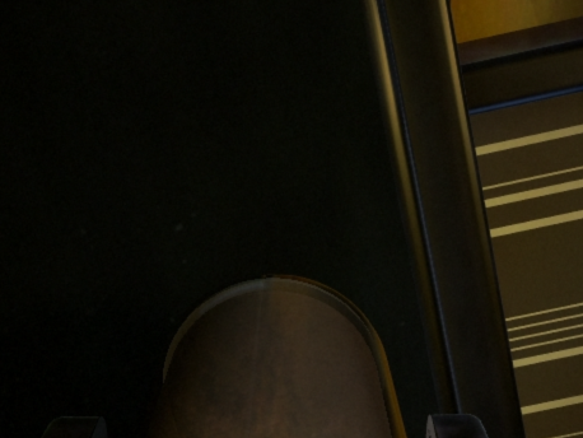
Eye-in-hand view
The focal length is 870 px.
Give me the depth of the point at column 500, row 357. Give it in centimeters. 20.8
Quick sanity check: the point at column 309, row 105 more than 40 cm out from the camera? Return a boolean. False
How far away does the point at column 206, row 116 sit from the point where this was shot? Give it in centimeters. 19.3
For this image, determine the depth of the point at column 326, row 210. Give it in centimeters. 19.7
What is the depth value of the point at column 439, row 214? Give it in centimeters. 20.1
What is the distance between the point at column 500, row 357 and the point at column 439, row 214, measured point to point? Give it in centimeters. 3.8
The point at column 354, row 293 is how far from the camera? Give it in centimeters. 20.1
